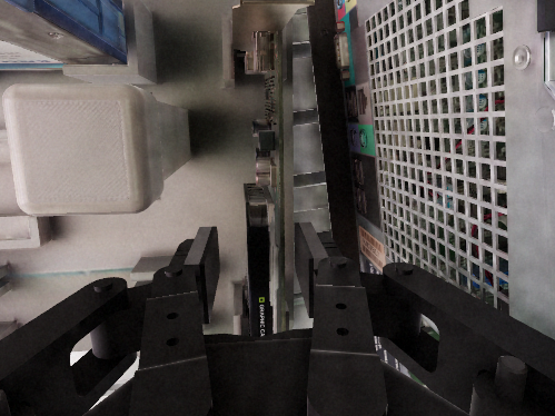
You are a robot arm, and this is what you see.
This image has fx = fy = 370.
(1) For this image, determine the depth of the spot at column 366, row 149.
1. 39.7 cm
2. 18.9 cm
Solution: 2.
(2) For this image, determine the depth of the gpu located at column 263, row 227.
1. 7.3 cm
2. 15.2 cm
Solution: 2.
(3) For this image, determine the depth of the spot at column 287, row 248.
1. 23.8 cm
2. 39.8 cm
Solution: 1.
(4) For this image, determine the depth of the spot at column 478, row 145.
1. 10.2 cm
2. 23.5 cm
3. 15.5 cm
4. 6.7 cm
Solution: 1.
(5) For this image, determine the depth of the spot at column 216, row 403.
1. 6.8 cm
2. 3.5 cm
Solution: 1.
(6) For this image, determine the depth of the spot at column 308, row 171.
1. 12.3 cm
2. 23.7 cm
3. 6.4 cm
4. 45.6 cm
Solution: 2.
